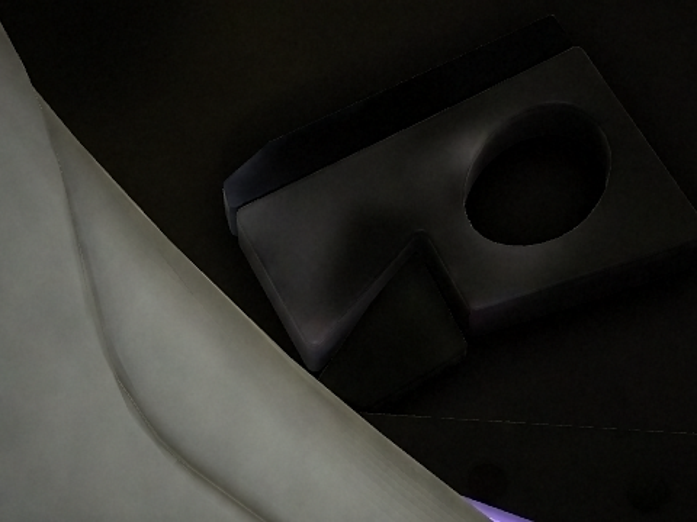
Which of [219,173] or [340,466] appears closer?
[340,466]

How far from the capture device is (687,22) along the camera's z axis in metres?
0.58

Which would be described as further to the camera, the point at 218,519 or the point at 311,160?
the point at 311,160

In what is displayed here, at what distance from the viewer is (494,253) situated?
21.85 inches

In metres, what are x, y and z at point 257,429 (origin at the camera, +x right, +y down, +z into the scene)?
(-0.006, 0.011, 0.228)

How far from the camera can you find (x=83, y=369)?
214 mm

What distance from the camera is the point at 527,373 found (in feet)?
1.85

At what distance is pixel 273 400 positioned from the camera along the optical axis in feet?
0.75

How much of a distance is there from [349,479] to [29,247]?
3.4cm

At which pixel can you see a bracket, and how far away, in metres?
[330, 231], 0.557 metres

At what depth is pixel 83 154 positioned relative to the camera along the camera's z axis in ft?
0.72

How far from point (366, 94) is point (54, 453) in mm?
371

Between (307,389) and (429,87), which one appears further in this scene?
(429,87)

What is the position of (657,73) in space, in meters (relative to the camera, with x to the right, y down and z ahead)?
(0.052, -0.032, 0.582)

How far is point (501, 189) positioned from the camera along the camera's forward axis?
1.885 ft

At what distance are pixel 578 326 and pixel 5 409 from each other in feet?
1.18

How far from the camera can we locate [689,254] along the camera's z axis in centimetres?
56.1
